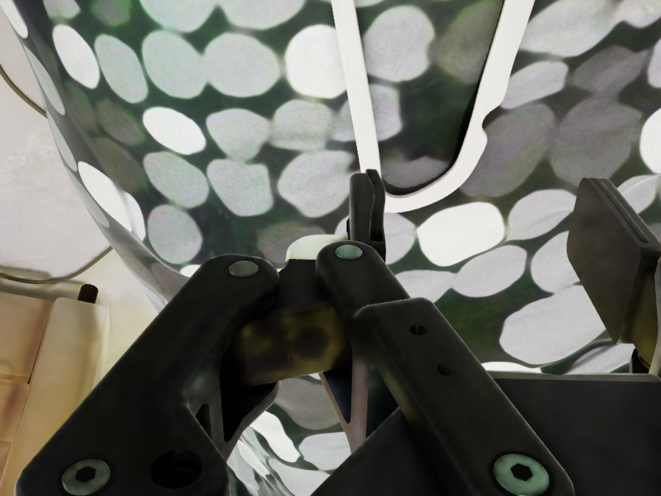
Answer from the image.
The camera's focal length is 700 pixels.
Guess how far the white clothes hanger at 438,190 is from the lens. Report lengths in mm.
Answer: ~406 millimetres
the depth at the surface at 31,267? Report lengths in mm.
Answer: ~1578 millimetres
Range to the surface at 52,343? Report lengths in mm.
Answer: ~1449 millimetres
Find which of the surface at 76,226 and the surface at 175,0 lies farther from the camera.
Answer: the surface at 76,226
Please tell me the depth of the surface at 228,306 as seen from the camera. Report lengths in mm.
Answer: ~110 millimetres
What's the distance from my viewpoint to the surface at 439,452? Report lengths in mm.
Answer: ~80 millimetres
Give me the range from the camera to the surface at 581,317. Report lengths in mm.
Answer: ~511 millimetres
